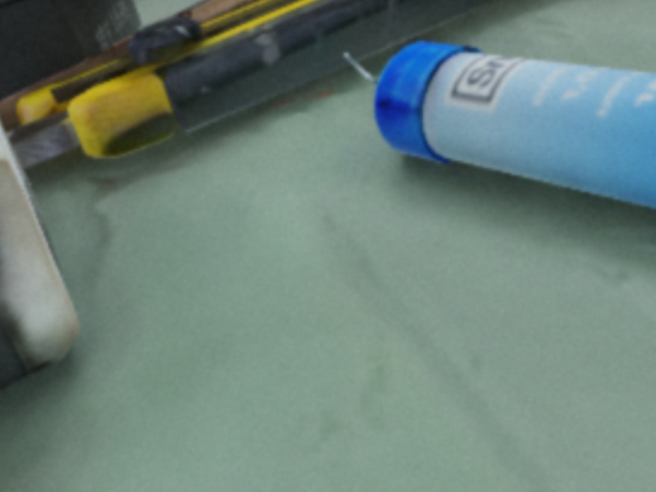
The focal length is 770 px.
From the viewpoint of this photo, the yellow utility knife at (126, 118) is 18.6 cm away.
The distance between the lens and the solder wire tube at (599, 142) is 12.3 cm.
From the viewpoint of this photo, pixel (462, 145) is 14.3 cm away.
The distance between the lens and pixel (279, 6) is 21.3 cm.
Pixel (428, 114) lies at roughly 14.6 cm from the camera.
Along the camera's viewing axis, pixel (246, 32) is 20.2 cm out.
